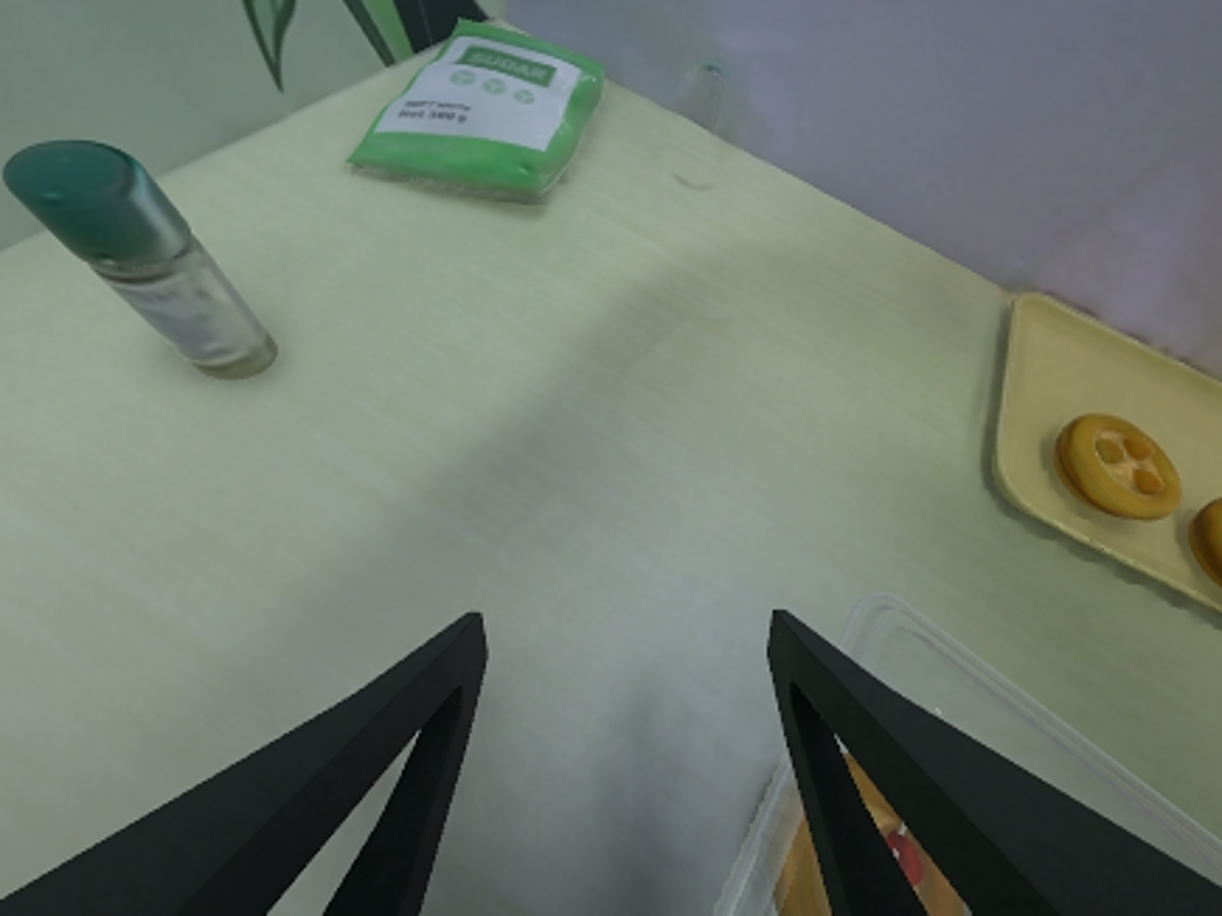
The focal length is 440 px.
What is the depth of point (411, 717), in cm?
6.9
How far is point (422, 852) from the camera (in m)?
0.074
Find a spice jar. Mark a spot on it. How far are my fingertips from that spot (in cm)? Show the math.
Where the fingertips would meet: pixel (627, 638), depth: about 10.2 cm
Spice jar: pixel (169, 299), depth: about 17.9 cm
Ahead = object depth - fingertip depth = 17.9 - 10.2 = 7.7 cm
Right of the fingertips: about -19.0 cm
Down from the fingertips: about -10.2 cm
Straight-line distance = sqrt(ahead^2 + right^2 + down^2) = sqrt(7.7^2 + (-19.0)^2 + (-10.2)^2) = 22.9 cm
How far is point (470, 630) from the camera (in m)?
0.092
